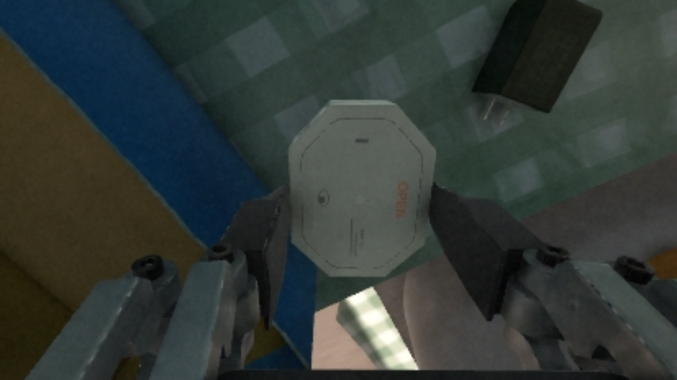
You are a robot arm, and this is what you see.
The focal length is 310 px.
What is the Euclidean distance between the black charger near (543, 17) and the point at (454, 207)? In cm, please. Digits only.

15.7

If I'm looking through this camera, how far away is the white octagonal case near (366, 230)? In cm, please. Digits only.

11.9

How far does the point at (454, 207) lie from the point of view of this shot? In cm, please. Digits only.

9.5

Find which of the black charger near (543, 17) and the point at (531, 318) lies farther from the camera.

black charger near (543, 17)

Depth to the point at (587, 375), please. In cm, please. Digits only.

4.3

